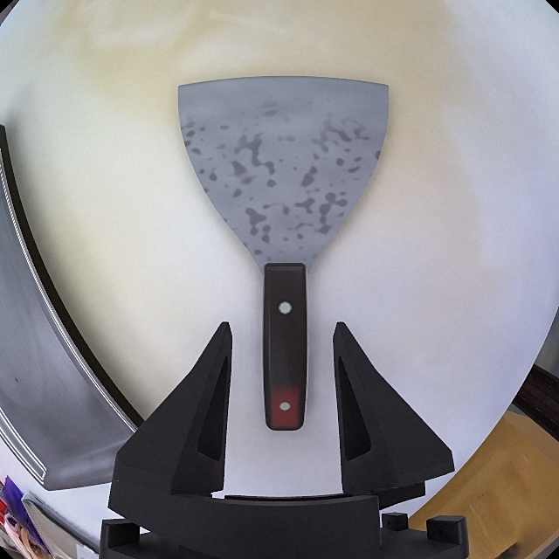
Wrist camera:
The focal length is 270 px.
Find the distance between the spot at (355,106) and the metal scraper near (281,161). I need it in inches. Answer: 2.1 in
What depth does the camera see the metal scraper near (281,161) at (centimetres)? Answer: 12.8 cm
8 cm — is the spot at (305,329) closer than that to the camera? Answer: no
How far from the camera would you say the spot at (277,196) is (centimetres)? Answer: 13.1 cm
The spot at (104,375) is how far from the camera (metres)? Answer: 0.148 m
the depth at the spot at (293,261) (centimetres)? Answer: 13.6 cm
